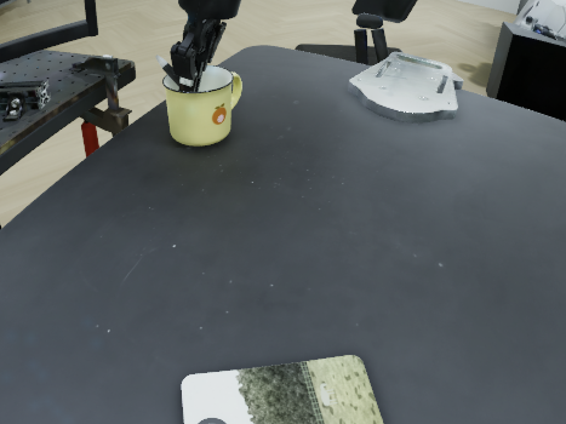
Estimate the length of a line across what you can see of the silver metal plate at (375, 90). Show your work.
Real size ≈ 18.0 cm
Edge pixels: (356, 76), (456, 101)
Size in pixels = √((456 − 356)² + (101 − 76)²) = 103 px
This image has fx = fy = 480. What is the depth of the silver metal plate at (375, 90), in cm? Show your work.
Distance = focal length × real size ÷ size in pixels = 480 × 18.0 ÷ 103 = 83.9 cm
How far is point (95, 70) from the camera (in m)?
0.637
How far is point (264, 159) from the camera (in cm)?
61.5
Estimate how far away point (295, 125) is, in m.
0.690
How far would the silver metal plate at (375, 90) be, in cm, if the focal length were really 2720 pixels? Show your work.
Distance = focal length × real size ÷ size in pixels = 2720 × 18.0 ÷ 103 = 475.3 cm
